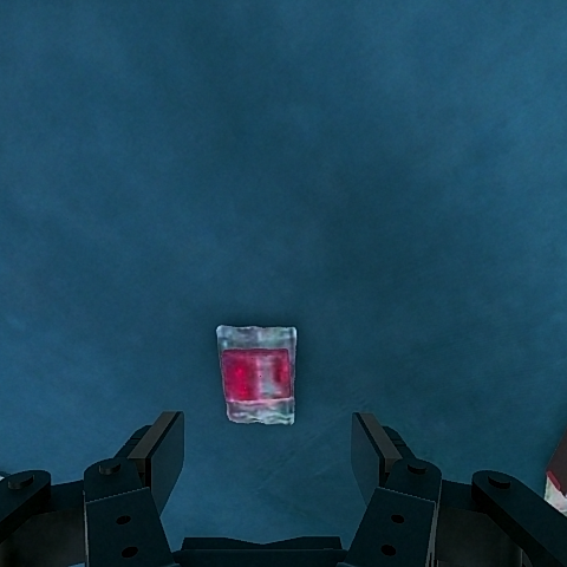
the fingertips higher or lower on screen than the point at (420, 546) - higher
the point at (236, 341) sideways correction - left by 2 cm
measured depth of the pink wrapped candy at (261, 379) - 21 cm
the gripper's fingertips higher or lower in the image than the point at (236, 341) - lower
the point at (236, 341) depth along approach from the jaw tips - 7 cm
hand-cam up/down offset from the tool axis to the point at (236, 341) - up by 2 cm
